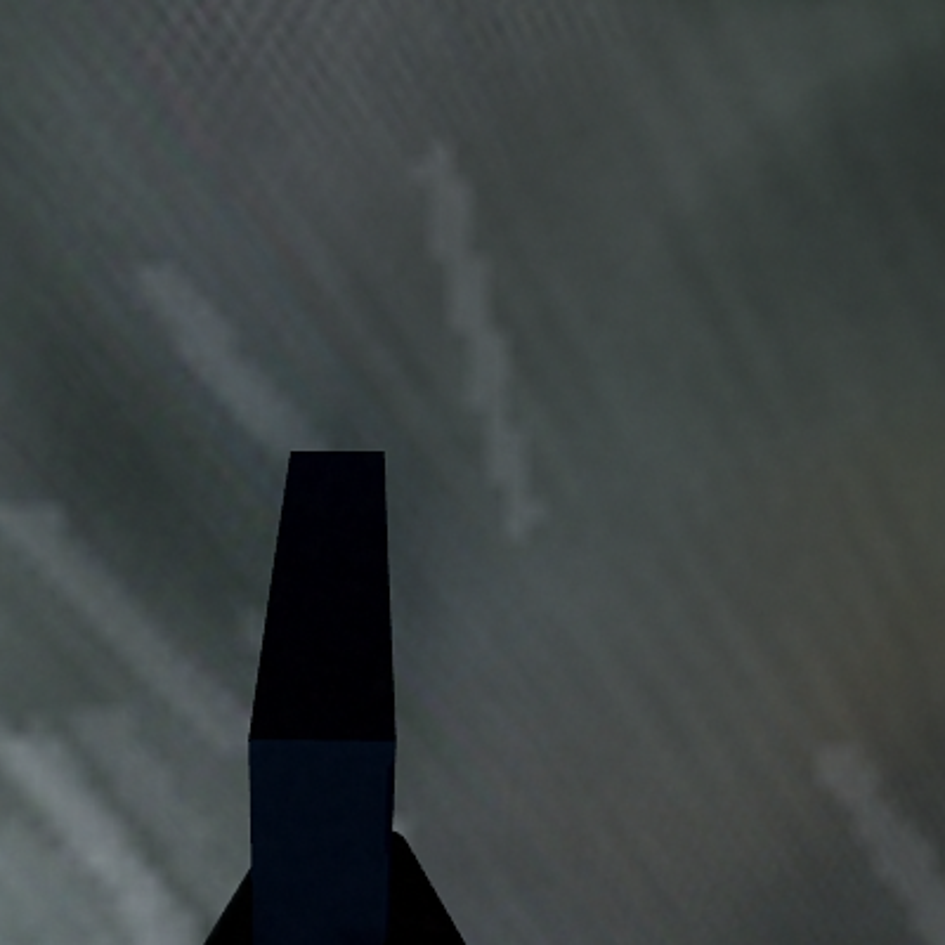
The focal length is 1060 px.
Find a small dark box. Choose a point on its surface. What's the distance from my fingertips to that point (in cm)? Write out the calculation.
Where the fingertips would meet: pixel (329, 886), depth ≈ 11.1 cm
Small dark box: pixel (310, 721), depth ≈ 7.8 cm
Forward = object depth - fingertip depth = 7.8 - 11.1 = -3.3 cm
Right of the fingertips ≈ -0.2 cm
Down from the fingertips ≈ -2.5 cm
Straight-line distance = √(forward² + right² + down²) = √((-3.3)² + (-0.2)² + (-2.5)²) = 4.1 cm
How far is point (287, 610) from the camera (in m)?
0.09
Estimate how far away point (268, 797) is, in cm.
7.8
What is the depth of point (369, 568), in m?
0.10
